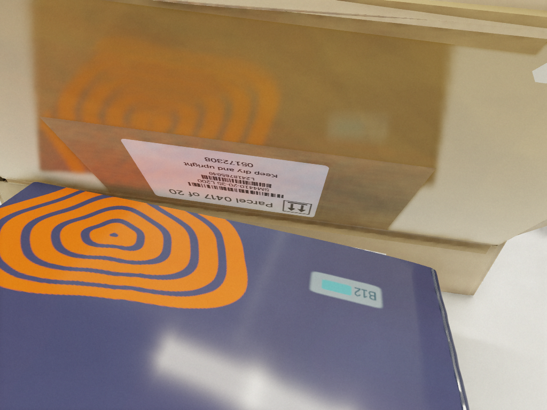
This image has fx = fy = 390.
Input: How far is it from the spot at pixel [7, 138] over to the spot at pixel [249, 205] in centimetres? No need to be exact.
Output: Approx. 10 centimetres.
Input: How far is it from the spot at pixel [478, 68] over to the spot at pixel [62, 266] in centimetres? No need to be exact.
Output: Approx. 14 centimetres.
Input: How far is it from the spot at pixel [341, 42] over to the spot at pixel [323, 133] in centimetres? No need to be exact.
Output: Approx. 4 centimetres.
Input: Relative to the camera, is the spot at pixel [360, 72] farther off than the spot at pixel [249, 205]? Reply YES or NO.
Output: NO.
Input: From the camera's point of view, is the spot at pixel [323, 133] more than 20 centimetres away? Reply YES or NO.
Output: NO.
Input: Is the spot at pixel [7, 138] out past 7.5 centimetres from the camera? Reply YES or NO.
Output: YES.
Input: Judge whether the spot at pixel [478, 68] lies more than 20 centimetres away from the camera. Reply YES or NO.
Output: NO.
